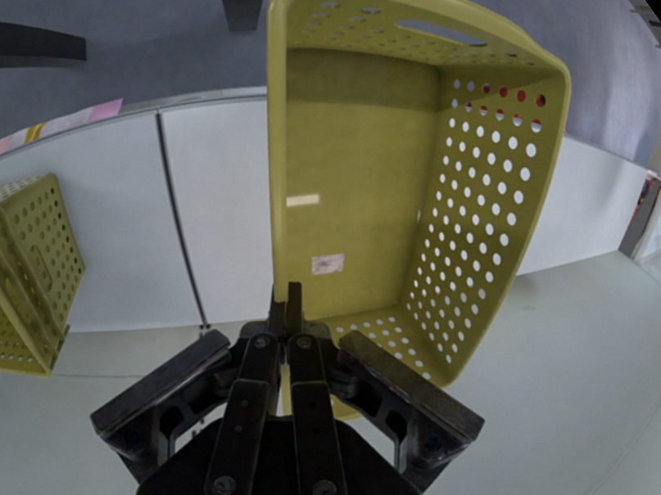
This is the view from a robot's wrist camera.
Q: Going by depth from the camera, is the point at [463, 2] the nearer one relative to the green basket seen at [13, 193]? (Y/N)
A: Y
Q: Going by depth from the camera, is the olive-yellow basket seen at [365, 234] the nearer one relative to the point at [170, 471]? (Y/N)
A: N
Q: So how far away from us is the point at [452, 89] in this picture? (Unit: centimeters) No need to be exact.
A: Roughly 20 centimeters
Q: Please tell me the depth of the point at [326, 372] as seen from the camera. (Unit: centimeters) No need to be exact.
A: Roughly 10 centimeters
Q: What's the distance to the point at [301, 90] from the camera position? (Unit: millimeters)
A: Roughly 186 millimeters
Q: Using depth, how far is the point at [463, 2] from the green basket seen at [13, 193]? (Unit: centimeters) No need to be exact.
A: Roughly 34 centimeters
